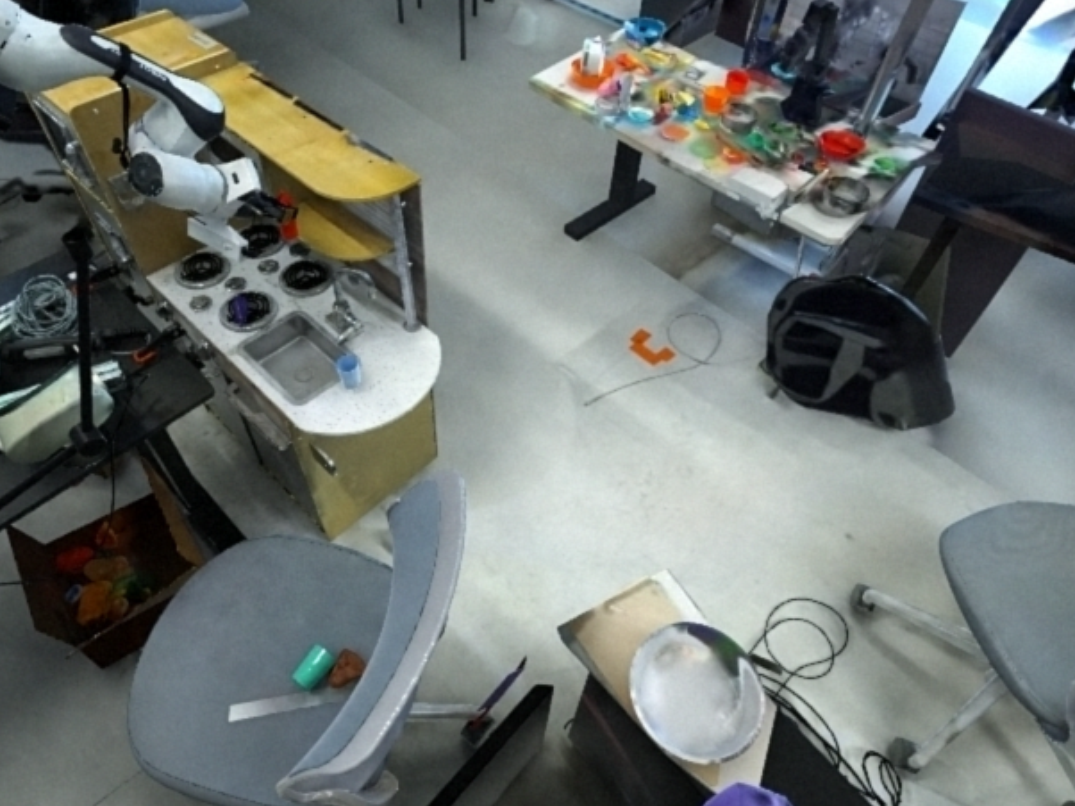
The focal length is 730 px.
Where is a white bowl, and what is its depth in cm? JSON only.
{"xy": [702, 676], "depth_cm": 121.7}
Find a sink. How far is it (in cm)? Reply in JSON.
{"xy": [308, 365], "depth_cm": 173.8}
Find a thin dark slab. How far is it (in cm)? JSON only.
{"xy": [495, 774], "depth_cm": 140.1}
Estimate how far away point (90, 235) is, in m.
2.696
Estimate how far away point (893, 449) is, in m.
2.250
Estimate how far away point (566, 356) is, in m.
2.448
